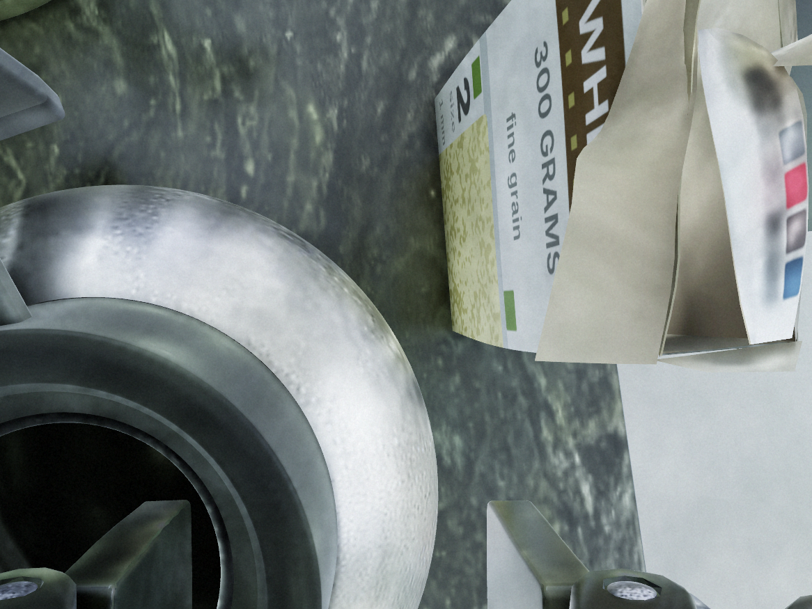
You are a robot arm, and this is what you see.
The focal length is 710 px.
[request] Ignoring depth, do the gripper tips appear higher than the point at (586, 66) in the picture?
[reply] No.
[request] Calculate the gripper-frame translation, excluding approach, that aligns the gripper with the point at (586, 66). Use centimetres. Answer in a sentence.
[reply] Pointing the fingers straight at the point at (586, 66) calls for a shift of 5.2 centimeters to the right and 9.3 centimeters up.
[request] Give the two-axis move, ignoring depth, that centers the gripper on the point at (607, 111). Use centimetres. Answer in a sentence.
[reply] The planar move that aligns the end effector with the point at (607, 111) is 5.3 centimeters to the right and 8.1 centimeters up.
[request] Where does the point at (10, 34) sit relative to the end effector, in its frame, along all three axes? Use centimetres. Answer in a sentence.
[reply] To touch the point at (10, 34), the robot must shift its gripper 13.3 centimeters to the left, 14.6 centimeters up and 15.3 centimeters forward.
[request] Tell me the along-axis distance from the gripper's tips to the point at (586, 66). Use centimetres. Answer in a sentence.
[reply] Along where the gripper points, the separation between its tips and the point at (586, 66) is 3.4 centimeters.
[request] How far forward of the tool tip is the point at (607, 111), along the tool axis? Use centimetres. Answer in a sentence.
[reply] Only counting the approach direction, the point at (607, 111) is forward of the fingertip plane by 2.6 centimeters.
